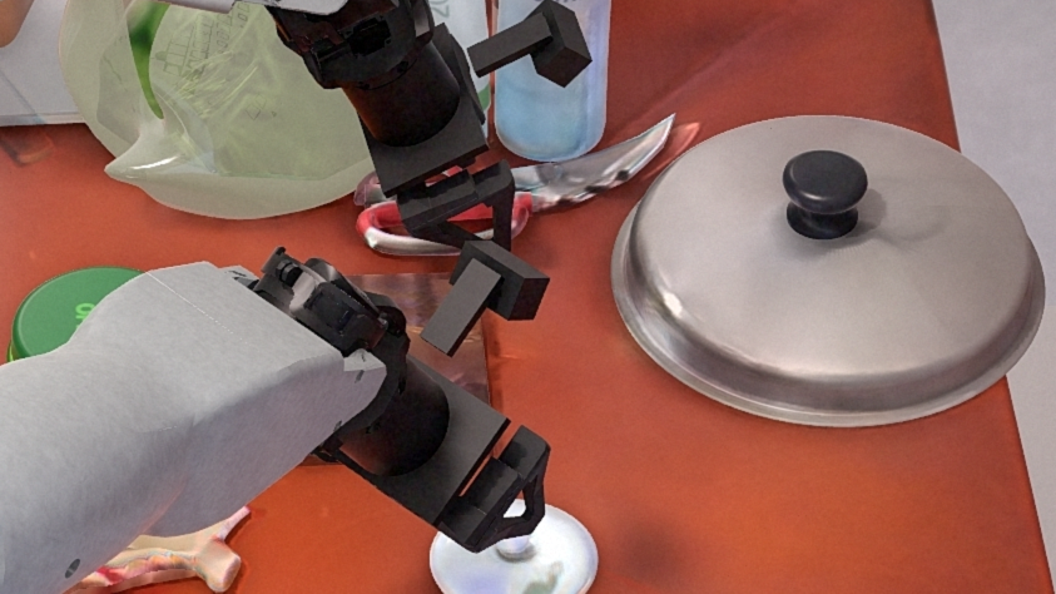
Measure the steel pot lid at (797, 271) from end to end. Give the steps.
Real size: about 24.9 cm
Endpoints: (611, 271), (1043, 271)
Size in the image = 1043 - 611 = 432 px
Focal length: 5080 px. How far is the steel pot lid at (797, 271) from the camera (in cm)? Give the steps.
Depth = focal length * real size / size in the image = 5080 * 24.9 / 432 = 292.8 cm
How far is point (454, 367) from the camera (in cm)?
285.8
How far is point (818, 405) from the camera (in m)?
2.841
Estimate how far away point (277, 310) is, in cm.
240.8
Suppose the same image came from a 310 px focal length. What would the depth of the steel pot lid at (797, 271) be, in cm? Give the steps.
Depth = focal length * real size / size in the image = 310 * 24.9 / 432 = 17.9 cm
